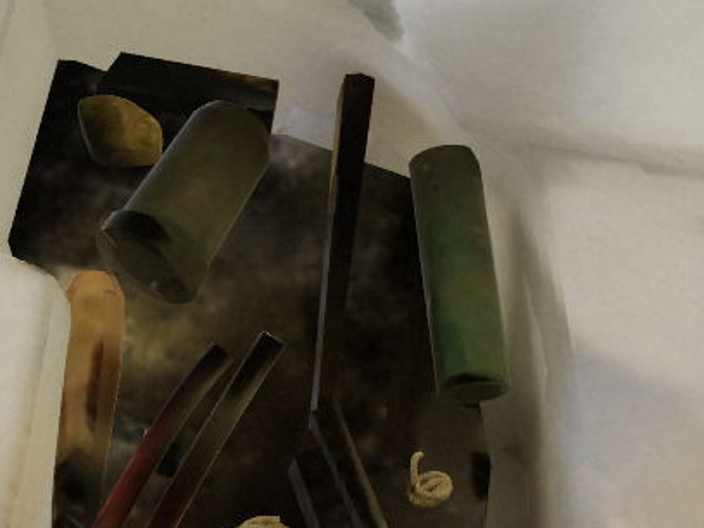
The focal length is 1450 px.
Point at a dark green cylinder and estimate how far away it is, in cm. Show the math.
Location: (484, 370)
Edges: (443, 145), (475, 401)
Size in the image = sqrt((475 - 443)**2 + (401 - 145)**2) = 258 px
True size ~ 12.9 cm
Depth = focal length * true size / size in the image = 1450 * 12.9 / 258 = 72.5 cm
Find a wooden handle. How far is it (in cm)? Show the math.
Location: (87, 368)
Edges: (59, 425), (111, 428)
Size in the image = sqrt((111 - 59)**2 + (428 - 425)**2) = 52 px
True size ~ 2.5 cm
Depth = focal length * true size / size in the image = 1450 * 2.5 / 52 = 69.7 cm
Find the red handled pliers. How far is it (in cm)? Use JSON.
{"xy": [247, 380], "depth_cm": 69.5}
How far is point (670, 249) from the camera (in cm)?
68.3
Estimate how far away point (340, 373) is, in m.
0.72
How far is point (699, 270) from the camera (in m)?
0.68
